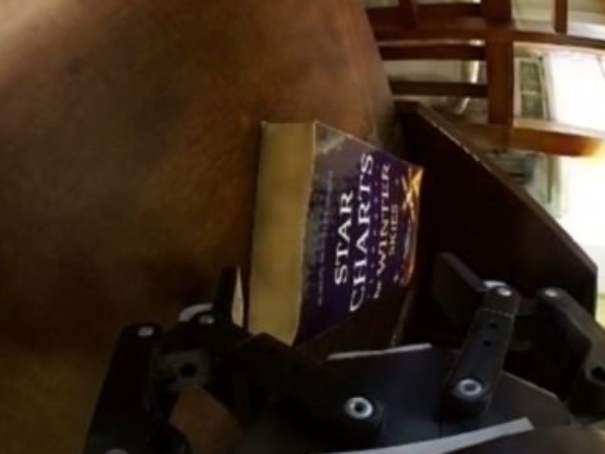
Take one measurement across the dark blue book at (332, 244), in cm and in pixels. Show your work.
Actual size ≈ 10.4 cm
Endpoints: (325, 332), (343, 132)
Size in pixels = √((343 − 325)² + (332 − 132)²) = 201 px
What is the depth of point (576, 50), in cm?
101.5
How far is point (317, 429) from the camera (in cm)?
7.1
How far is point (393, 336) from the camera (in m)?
0.433
